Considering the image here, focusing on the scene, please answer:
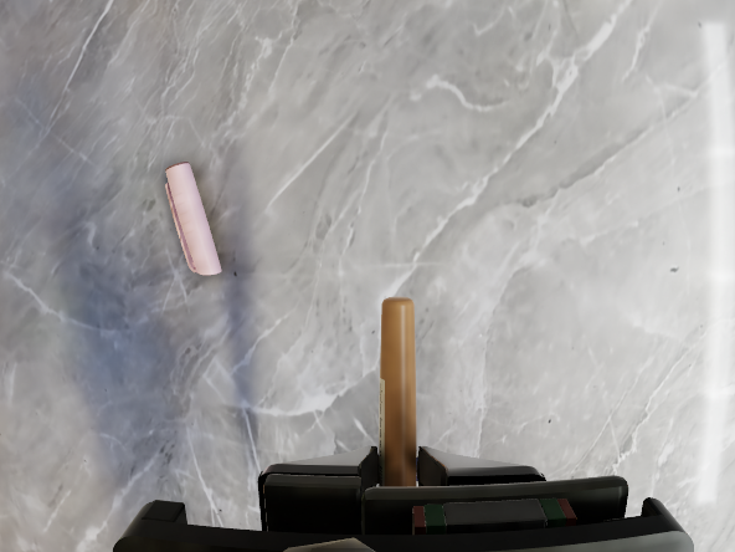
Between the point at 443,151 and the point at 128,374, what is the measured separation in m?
0.22

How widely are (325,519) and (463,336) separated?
198 millimetres

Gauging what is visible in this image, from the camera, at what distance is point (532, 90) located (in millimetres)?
279

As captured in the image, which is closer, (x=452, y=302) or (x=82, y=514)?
(x=452, y=302)

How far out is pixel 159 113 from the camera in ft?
1.00

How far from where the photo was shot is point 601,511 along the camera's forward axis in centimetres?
10.6

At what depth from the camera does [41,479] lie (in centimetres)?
35.5

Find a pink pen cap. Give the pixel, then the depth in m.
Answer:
(181,175), 0.295 m

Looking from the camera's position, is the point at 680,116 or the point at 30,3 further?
the point at 30,3

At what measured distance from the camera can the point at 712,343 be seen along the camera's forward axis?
0.936 ft

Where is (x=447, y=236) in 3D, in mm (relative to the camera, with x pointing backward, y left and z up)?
(-295, -39, 19)

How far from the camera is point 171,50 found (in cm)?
29.9

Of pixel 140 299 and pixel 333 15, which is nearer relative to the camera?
pixel 333 15

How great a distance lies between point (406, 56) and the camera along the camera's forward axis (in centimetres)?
28.4

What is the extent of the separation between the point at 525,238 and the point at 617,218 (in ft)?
0.16

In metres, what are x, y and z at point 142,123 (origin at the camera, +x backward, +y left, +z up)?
(-0.308, 0.123, 0.081)

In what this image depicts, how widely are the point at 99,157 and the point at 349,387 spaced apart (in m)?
0.19

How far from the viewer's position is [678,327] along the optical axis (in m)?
0.29
